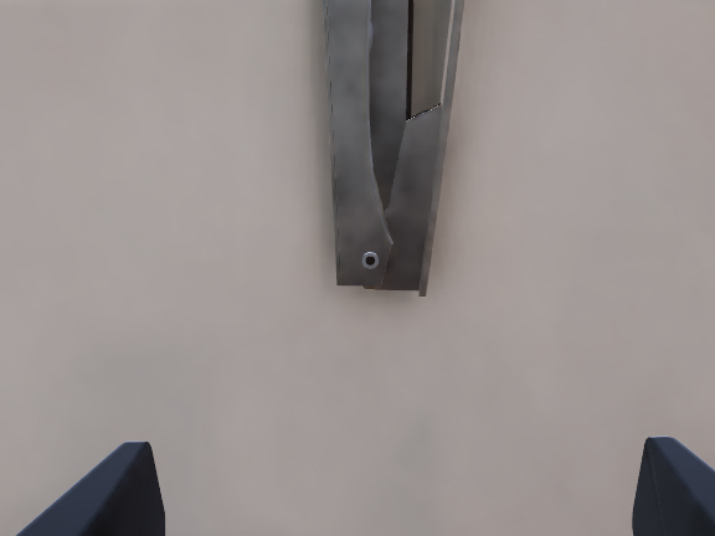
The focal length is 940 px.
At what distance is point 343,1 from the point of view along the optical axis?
0.17 metres

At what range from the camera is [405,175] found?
18.1cm

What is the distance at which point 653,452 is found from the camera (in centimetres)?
10.1

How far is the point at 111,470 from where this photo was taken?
97 mm

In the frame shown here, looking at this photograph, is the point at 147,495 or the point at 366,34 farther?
the point at 366,34

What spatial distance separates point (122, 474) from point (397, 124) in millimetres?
102

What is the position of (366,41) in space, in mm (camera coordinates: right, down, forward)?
(2, -42, 176)

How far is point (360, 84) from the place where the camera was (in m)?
0.18

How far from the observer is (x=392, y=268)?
0.18m

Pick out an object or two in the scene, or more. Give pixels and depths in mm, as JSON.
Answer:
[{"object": "gray stapler", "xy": [366, 57], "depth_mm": 176}]

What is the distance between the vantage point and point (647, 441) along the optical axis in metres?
0.10

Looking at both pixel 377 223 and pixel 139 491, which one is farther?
pixel 377 223

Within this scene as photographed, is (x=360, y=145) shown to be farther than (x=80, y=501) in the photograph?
Yes

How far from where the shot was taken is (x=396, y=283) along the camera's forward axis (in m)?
0.18

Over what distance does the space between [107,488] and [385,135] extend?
10.4cm

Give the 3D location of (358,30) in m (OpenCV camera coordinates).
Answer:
(0.000, -0.044, 0.176)
